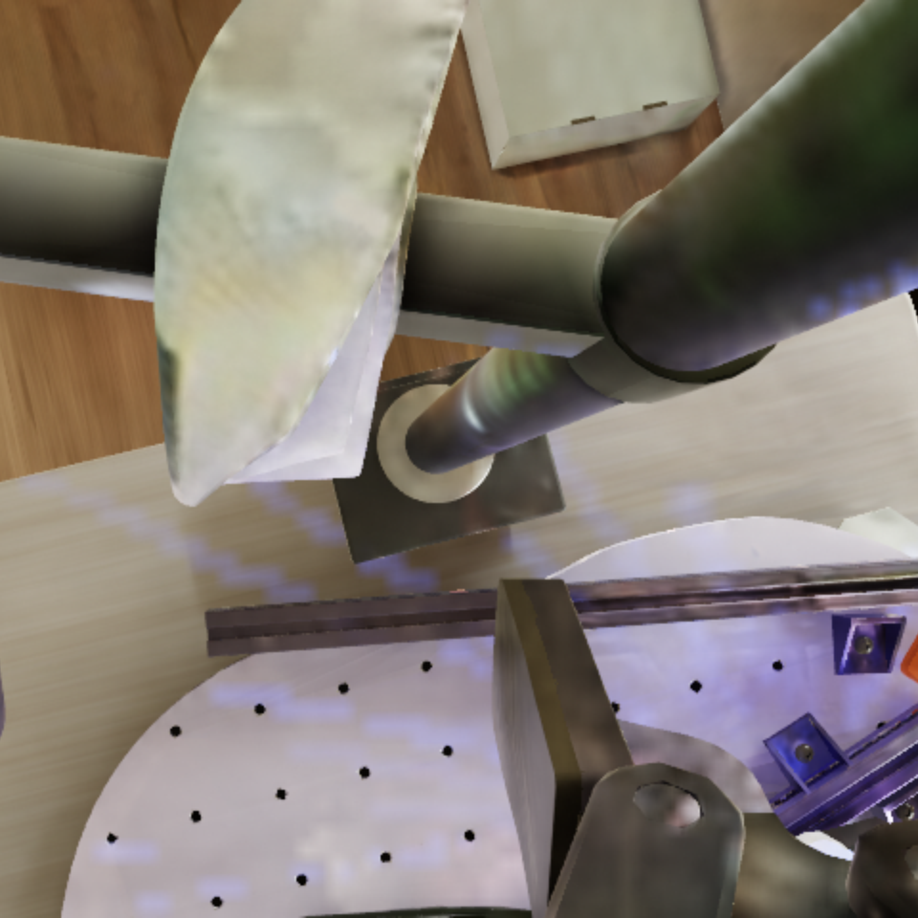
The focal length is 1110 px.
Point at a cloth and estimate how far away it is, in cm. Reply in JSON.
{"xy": [303, 184], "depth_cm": 16.7}
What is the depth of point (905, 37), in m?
0.090
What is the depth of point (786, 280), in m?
0.126
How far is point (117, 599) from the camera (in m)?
0.519
